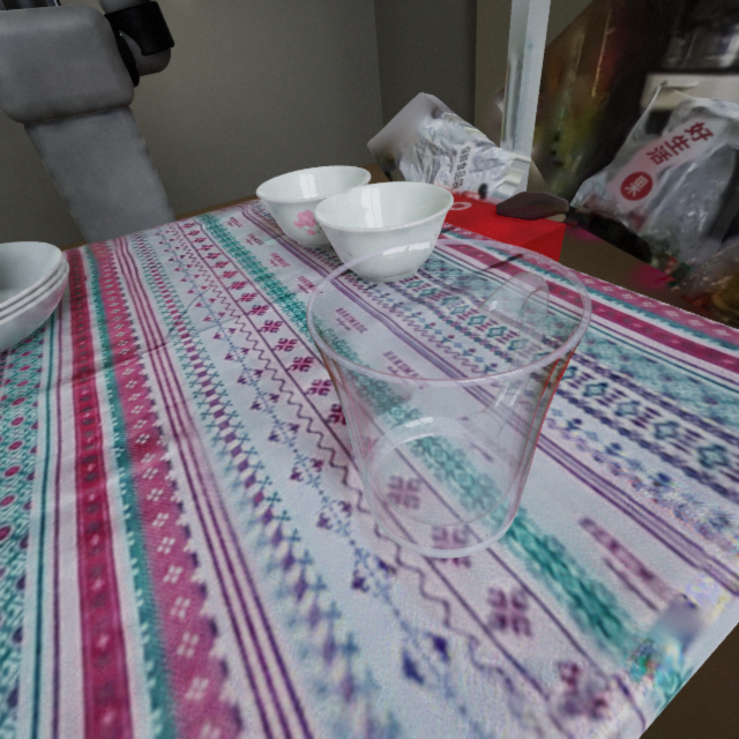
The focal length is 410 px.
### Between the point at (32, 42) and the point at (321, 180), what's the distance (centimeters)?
54.9 cm

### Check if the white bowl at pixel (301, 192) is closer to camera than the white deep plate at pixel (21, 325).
no

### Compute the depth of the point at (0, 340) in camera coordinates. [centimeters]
28.7 cm

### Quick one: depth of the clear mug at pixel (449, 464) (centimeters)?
11.4 cm

